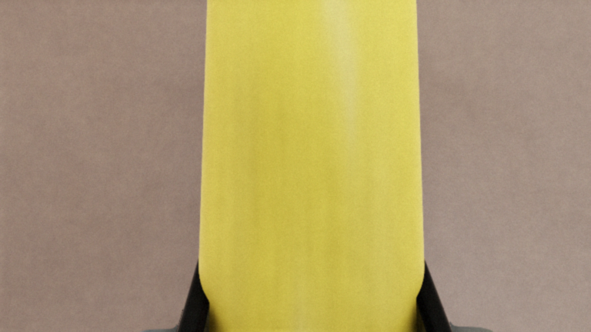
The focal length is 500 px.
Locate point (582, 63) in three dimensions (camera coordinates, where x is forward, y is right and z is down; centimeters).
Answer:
(21.8, 12.5, -4.5)

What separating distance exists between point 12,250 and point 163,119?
0.095 m

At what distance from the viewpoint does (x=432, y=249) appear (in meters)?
0.225

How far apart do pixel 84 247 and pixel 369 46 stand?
0.176 metres

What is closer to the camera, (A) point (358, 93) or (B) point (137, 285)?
(A) point (358, 93)

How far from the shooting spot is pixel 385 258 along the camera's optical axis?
0.114m

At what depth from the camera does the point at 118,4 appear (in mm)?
229

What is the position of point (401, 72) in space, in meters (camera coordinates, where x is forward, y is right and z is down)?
(0.125, 0.026, -0.023)

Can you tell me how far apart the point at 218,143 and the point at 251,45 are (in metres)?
0.025

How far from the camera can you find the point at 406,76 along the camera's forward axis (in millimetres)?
127

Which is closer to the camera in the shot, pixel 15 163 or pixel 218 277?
pixel 218 277

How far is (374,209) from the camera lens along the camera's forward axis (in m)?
0.114

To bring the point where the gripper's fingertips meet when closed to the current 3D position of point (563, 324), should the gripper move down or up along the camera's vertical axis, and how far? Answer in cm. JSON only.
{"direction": "down", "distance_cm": 3.9}

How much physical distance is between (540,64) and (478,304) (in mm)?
110

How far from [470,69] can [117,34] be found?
160 millimetres

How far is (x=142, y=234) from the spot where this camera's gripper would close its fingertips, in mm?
112

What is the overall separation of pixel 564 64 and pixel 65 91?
224mm

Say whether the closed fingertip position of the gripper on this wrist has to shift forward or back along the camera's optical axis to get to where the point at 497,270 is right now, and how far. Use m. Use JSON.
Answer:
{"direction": "forward", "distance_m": 0.075}

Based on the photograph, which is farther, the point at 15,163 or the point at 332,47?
the point at 15,163

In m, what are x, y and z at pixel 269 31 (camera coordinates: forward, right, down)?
(0.119, -0.006, -0.032)

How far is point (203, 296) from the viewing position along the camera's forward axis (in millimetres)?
122

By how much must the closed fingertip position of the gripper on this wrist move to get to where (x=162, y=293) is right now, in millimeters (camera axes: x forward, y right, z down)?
(84, -66, 28)

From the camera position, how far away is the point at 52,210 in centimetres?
23.4

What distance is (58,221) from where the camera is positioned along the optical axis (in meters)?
0.234

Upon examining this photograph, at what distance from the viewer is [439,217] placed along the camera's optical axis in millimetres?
224
